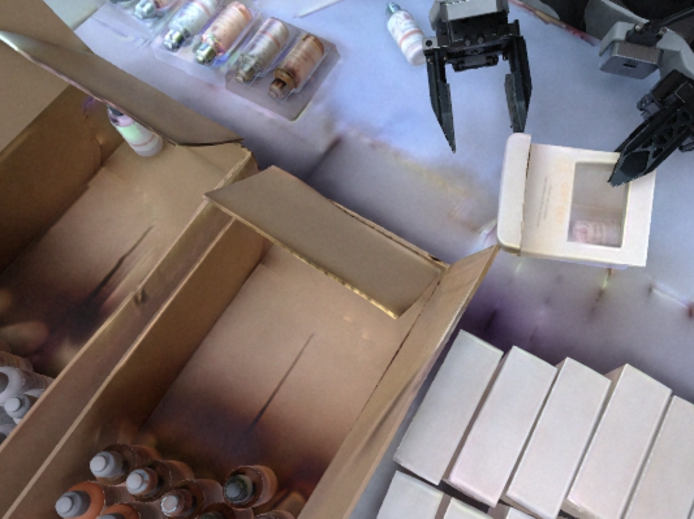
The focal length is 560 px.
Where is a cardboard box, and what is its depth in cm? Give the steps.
Location: (572, 194)
Edges: (568, 259), (581, 148)
Size in pixels = sqrt((581 - 568)^2 + (259 - 148)^2) = 112 px
Real size: about 9.1 cm
Distance from the camera = focal length * real size / size in pixels = 560 * 9.1 / 112 = 45.5 cm
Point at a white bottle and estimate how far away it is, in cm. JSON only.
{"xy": [199, 7], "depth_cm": 58.7}
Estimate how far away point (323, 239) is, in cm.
38.4
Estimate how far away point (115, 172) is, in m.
0.541
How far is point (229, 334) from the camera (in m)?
0.485
